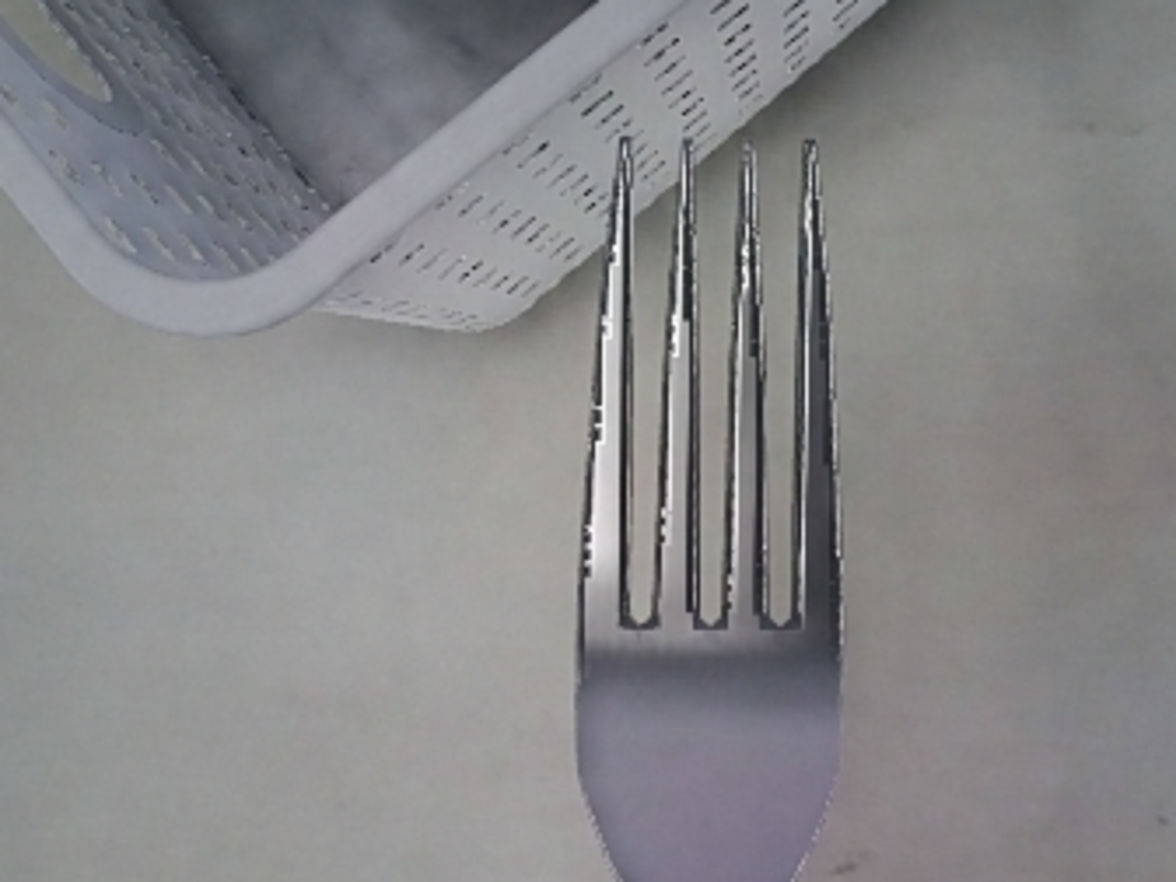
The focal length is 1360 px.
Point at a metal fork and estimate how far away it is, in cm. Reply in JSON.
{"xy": [666, 736], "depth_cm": 12.3}
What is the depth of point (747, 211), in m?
0.124
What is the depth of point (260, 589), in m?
0.235
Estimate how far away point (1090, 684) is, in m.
0.224
